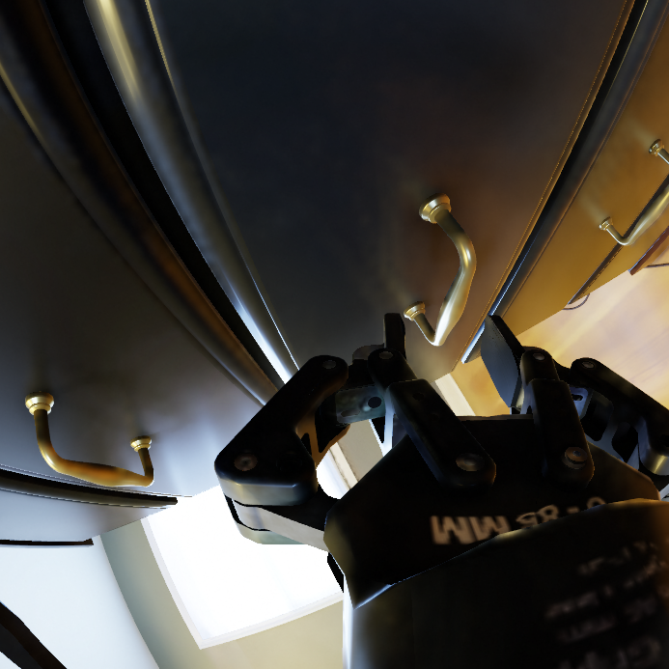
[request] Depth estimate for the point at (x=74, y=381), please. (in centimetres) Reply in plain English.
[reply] I'd estimate 14.3 cm.
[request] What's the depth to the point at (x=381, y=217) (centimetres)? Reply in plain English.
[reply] Looks like 14.9 cm.
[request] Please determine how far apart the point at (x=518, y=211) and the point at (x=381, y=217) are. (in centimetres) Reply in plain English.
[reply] approx 9.8 cm
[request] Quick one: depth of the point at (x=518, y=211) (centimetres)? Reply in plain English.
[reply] Around 18.9 cm.
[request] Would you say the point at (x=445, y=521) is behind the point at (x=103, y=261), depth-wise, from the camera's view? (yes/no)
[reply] No.
